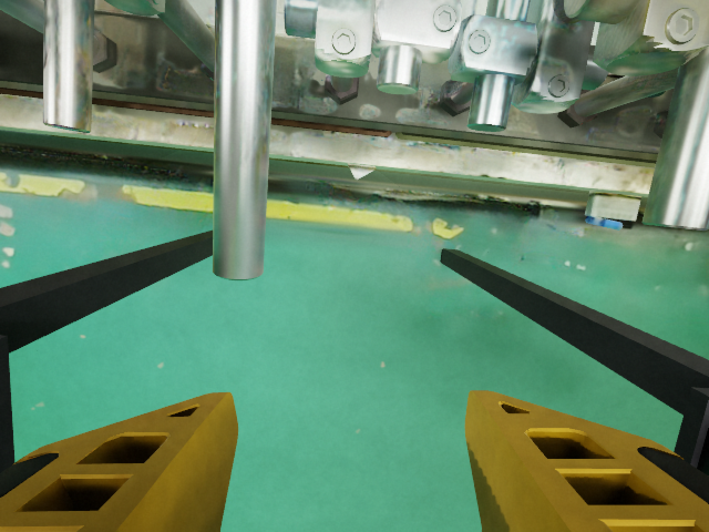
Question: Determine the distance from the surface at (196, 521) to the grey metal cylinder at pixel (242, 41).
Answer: 6 inches

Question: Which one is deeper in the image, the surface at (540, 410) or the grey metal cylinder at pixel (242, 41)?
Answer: the grey metal cylinder at pixel (242, 41)

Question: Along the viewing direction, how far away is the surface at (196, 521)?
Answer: 3 inches

